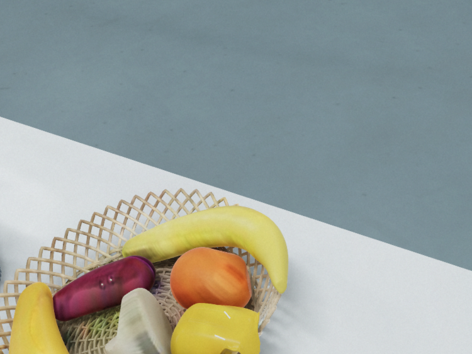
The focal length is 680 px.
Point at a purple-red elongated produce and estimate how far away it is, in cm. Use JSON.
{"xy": [107, 279], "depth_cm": 68.1}
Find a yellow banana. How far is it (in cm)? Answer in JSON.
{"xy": [248, 226], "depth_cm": 64.3}
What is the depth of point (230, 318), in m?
0.589
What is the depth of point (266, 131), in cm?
206.3
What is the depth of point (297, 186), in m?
1.870
